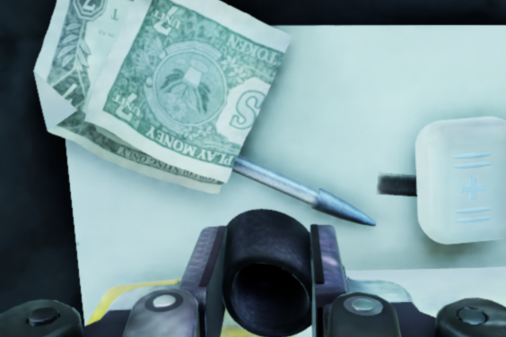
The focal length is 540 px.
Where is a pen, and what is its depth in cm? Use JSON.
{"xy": [253, 171], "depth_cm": 22.5}
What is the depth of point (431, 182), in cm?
21.6
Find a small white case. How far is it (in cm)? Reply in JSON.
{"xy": [466, 186], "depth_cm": 21.4}
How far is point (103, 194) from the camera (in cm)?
23.1
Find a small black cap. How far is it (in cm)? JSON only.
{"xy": [267, 273], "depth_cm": 14.2}
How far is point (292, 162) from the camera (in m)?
0.232
